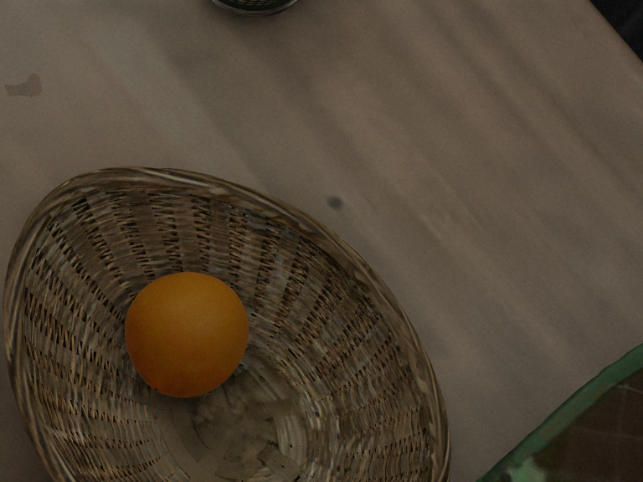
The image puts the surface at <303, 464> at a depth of 0.816 metres.
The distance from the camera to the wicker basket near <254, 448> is 0.824 metres.
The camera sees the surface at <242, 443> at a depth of 0.827 metres.
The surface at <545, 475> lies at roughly 0.767 metres from the camera.
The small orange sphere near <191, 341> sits 0.795 metres from the camera.
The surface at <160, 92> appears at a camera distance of 0.912 metres.
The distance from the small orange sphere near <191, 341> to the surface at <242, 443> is 0.063 metres.
